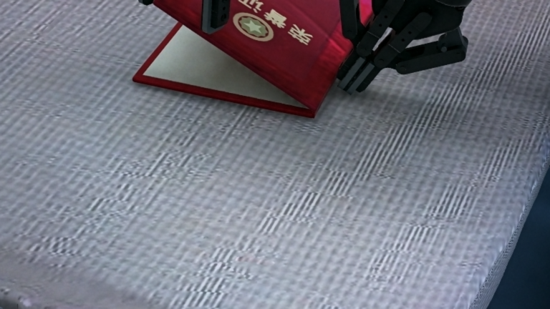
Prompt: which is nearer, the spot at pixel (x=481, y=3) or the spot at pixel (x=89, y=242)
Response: The spot at pixel (x=89, y=242).

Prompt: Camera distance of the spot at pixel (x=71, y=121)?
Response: 1.24 metres.

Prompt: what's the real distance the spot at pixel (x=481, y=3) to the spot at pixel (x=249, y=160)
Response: 0.38 metres.

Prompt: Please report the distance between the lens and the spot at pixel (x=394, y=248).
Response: 1.12 metres.

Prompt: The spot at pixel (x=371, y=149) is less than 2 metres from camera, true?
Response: Yes.

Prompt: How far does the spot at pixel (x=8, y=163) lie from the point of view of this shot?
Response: 1.18 metres.

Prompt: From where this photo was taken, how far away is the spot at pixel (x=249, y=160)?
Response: 1.21 metres.

